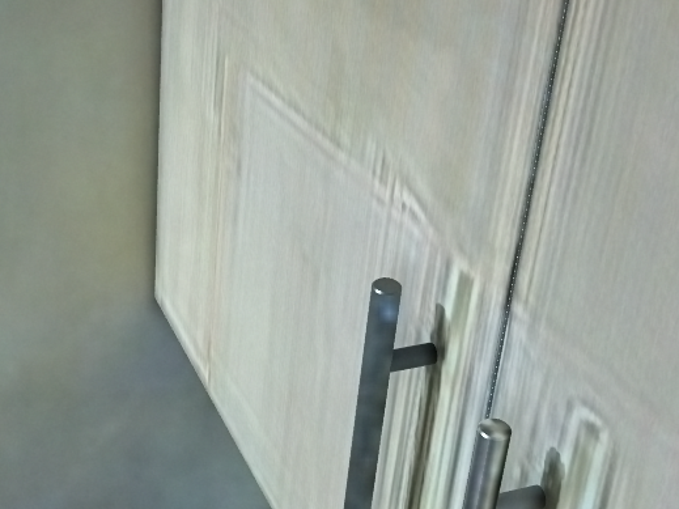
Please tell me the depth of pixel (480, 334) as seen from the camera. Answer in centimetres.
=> Pixel (480, 334) sits 59.4 centimetres from the camera.
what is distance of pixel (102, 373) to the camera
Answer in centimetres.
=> The estimated depth of pixel (102, 373) from the camera is 104.3 centimetres.
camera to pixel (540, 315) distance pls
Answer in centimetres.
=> From the lens, pixel (540, 315) is about 55.0 centimetres away.
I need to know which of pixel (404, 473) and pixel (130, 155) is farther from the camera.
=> Checking pixel (404, 473) against pixel (130, 155), the farther from the camera turns out to be pixel (130, 155).
